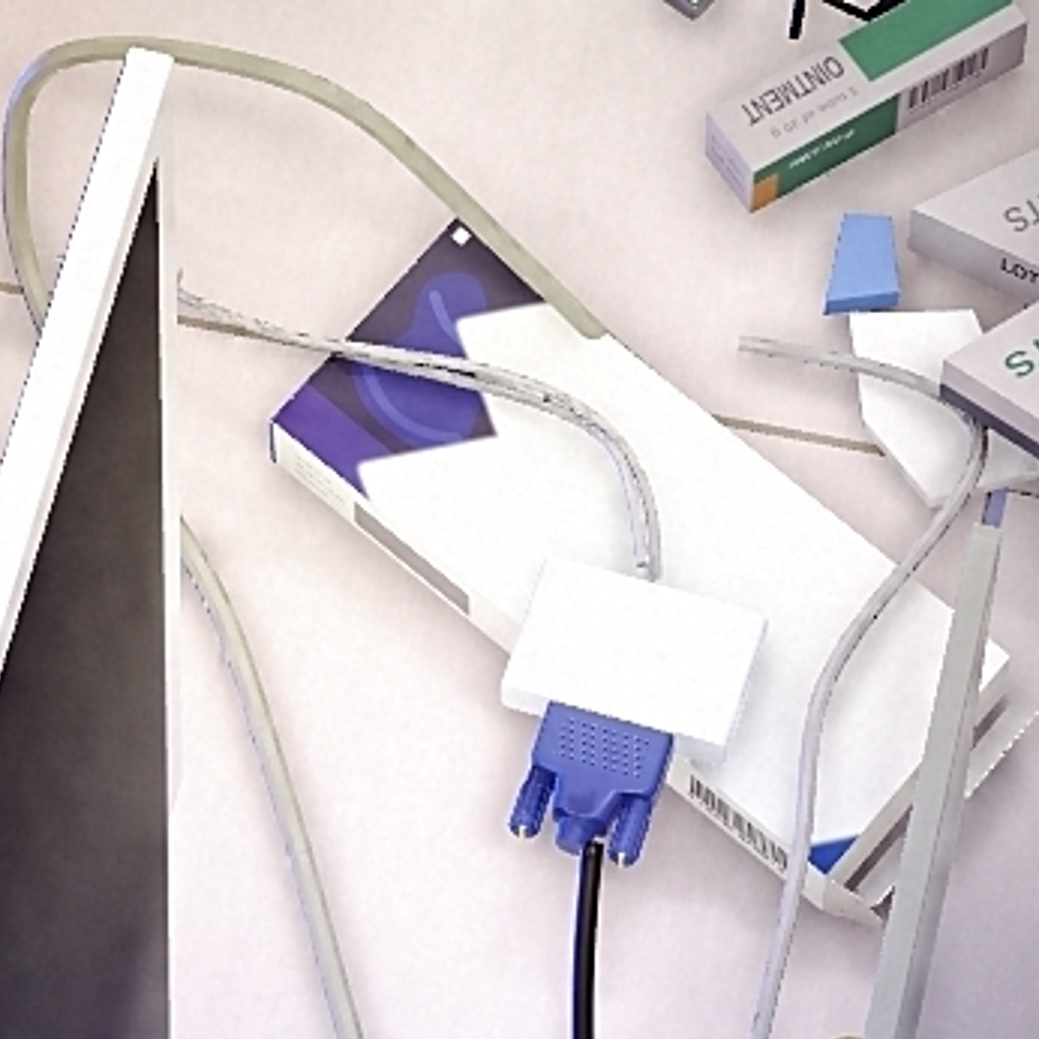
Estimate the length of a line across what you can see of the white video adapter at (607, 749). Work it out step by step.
Real size ≈ 7.2 cm
Endpoints: (576, 855), (655, 586)
Size in the image = √((655 - 576)² + (855 - 586)²) = 280 px
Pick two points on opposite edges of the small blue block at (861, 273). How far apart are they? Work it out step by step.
Real size ≈ 2.6 cm
Endpoints: (861, 213), (861, 309)
Size in the image = 309 - 213 = 96 px
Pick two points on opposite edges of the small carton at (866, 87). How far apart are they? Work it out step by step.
Real size ≈ 2.9 cm
Endpoints: (839, 39), (892, 134)
Size in the image = √((892 - 839)² + (134 - 39)²) = 109 px
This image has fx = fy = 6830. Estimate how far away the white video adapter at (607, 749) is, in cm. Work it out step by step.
Distance = focal length × real size / size in the image = 6830 × 7.2 / 280 = 175.6 cm
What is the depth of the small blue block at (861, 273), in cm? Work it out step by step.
Distance = focal length × real size / size in the image = 6830 × 2.6 / 96 = 185.0 cm
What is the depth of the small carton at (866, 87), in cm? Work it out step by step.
Distance = focal length × real size / size in the image = 6830 × 2.9 / 109 = 181.7 cm
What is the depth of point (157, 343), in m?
1.236
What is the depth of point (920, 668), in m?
1.677
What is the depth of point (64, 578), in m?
1.203
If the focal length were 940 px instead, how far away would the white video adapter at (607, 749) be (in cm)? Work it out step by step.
Distance = focal length × real size / size in the image = 940 × 7.2 / 280 = 24.2 cm
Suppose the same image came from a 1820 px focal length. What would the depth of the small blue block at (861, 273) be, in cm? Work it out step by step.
Distance = focal length × real size / size in the image = 1820 × 2.6 / 96 = 49.3 cm
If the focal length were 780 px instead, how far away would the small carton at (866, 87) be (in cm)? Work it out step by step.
Distance = focal length × real size / size in the image = 780 × 2.9 / 109 = 20.8 cm
